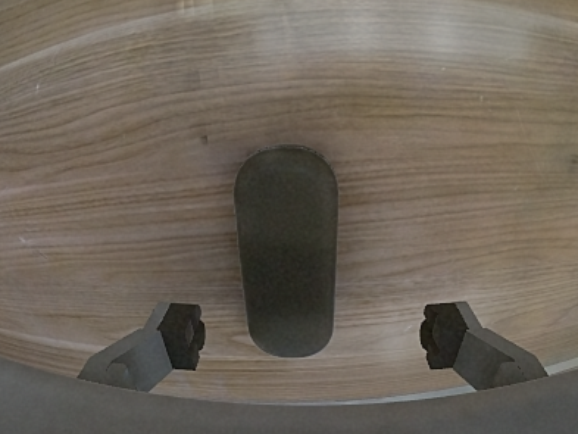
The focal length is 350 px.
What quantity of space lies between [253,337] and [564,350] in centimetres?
34.0

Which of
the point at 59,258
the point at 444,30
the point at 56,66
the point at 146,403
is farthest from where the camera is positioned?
the point at 59,258

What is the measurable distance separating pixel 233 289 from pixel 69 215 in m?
0.152

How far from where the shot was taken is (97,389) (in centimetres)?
6.6

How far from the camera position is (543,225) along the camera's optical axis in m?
0.229

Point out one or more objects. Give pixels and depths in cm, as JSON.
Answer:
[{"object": "black glasses case", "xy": [305, 205], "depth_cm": 19.8}]

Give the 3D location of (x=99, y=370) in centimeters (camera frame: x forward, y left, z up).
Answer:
(8.0, 5.3, -4.2)

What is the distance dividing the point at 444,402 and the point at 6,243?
381 mm

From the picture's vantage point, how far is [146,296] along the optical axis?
10.92 inches

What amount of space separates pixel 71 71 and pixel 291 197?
18.8 centimetres

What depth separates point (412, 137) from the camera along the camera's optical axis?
0.212 metres

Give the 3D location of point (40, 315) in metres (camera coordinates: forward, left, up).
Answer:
(0.304, 0.273, -0.106)

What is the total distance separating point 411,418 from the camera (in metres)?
0.059

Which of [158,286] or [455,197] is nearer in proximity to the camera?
[455,197]

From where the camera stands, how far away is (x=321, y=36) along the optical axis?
19.2cm

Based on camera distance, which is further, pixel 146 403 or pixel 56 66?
pixel 56 66

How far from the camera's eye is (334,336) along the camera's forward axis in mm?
280

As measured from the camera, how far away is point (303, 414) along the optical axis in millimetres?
63
